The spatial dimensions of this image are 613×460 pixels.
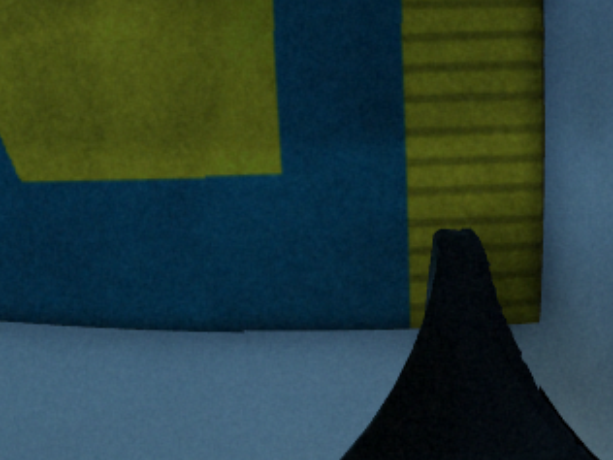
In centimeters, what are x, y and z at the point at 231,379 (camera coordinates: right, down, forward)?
(-2.0, 4.0, 18.1)

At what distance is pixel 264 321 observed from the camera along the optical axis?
169 millimetres

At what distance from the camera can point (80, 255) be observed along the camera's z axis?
170 mm

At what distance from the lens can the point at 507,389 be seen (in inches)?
2.79

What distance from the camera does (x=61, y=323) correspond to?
0.581 ft

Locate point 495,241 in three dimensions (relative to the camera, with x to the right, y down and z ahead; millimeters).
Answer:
(44, 3, 156)

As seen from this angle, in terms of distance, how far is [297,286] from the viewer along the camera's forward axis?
0.542ft

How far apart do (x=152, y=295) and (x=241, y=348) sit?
0.027 metres

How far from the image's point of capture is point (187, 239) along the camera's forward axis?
165 millimetres

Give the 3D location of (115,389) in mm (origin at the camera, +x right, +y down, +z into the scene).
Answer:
(-54, 45, 187)

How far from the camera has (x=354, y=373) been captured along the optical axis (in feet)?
0.578

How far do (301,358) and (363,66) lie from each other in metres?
0.076

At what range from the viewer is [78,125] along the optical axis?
0.160m

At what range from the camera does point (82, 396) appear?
0.622 ft
